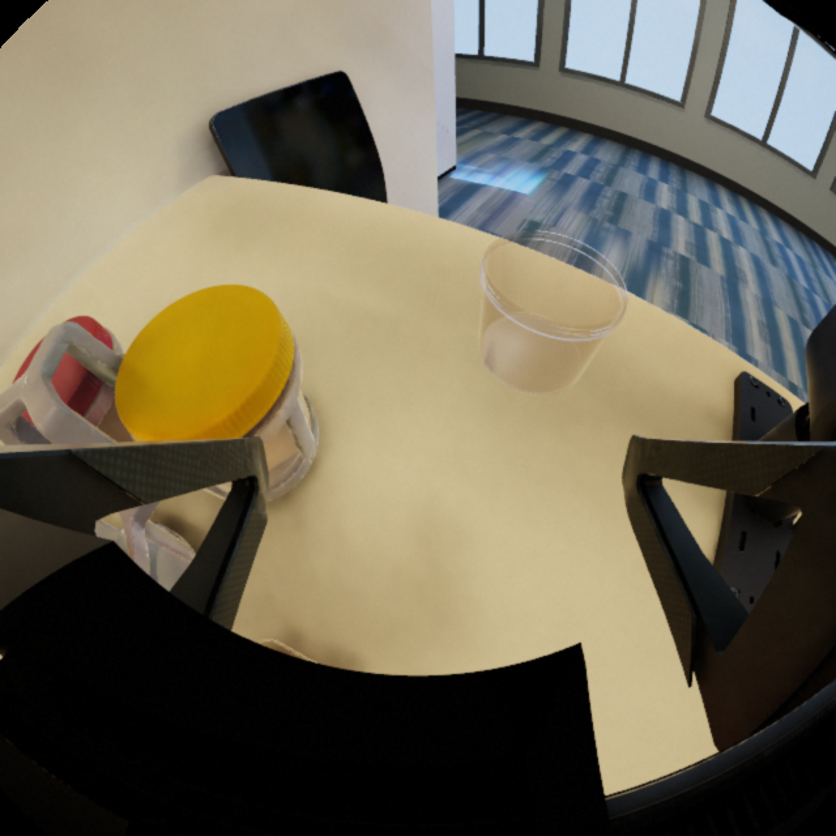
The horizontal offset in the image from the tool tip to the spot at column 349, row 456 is 4.8cm to the left.
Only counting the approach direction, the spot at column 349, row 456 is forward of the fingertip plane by 11.8cm.
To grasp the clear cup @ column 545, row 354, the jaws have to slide right.
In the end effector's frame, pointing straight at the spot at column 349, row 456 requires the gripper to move down.
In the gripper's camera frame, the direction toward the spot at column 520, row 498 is down.
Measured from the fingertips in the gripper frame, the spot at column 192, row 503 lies 14.8cm to the left, 7.9cm down and 9.3cm forward.
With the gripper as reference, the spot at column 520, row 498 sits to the right.
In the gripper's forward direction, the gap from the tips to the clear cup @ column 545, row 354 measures 11.8cm.
